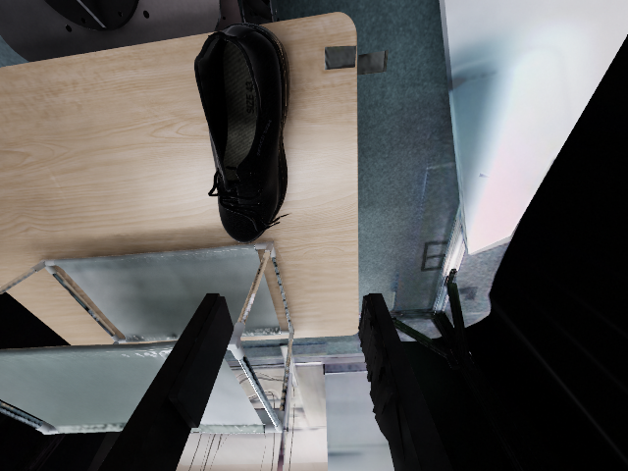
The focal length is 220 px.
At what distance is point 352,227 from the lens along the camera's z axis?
38.5 cm

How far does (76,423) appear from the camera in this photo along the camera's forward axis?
15.82 inches

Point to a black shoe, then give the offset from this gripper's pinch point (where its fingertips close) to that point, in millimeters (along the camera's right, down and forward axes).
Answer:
[250,131], offset (-73, -178, 164)

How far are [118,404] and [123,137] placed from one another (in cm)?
42.0

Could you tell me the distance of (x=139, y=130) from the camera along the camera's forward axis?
0.31m

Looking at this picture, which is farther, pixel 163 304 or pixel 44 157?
pixel 163 304

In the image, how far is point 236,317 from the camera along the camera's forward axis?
0.52 meters

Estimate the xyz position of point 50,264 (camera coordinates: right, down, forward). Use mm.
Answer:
(-526, 58, 432)

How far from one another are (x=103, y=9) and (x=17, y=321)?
1.51 meters

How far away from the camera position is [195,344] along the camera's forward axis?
0.09 m

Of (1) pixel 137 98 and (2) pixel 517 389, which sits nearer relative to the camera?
(1) pixel 137 98

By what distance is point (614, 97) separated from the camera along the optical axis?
0.69 meters

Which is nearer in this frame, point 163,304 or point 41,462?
point 163,304

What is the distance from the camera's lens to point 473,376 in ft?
3.48

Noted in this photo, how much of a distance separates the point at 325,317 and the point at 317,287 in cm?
10.0

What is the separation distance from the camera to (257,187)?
25.5cm

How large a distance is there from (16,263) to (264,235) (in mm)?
529

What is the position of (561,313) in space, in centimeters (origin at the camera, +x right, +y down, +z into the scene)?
(99.9, 31.4, 87.2)
